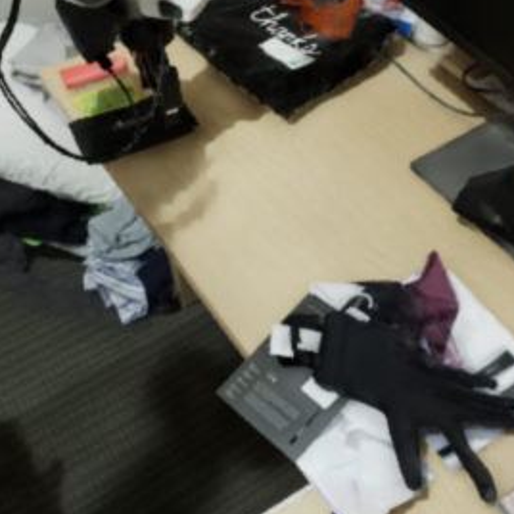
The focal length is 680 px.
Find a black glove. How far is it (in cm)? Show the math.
Pixel: (351, 371)
Edges: (270, 340), (467, 442)
Span in pixels = sqrt((467 - 270)^2 + (442 - 340)^2) = 222 px
Actual span ≈ 22.8 cm
Depth = focal length * actual span / span in pixels = 680 * 22.8 / 222 = 69.8 cm
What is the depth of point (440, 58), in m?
1.130
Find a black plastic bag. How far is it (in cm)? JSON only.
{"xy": [246, 41], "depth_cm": 114.1}
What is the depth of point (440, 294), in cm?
80.5
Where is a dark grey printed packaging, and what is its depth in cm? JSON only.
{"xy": [279, 420], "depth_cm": 72.8}
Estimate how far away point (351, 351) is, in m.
0.729
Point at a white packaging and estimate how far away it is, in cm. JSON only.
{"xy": [476, 330], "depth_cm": 78.7}
